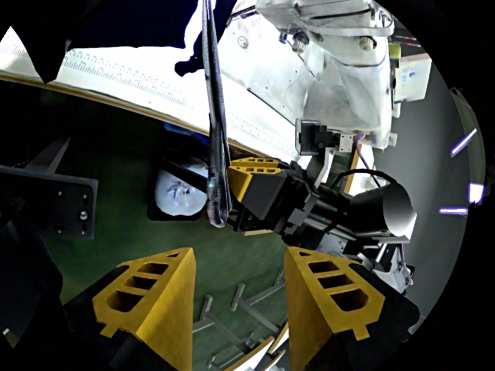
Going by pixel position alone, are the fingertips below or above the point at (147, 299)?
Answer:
In the image, the fingertips are above the point at (147, 299).
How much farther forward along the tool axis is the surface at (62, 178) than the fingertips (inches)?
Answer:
Looks like 3.0 in.
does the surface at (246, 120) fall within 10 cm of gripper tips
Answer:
no
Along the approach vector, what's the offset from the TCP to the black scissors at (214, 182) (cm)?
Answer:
I'd say 8.6 cm.
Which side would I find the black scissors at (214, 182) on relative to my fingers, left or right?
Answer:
Left, judging by the image.
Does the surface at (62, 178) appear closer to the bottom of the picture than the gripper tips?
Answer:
No.
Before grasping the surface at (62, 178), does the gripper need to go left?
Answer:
yes
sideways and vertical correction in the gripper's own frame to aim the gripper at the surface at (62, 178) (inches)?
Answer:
The gripper should go 8.1 in to the left and 0.5 in up.
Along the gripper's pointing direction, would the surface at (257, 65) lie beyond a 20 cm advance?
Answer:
yes
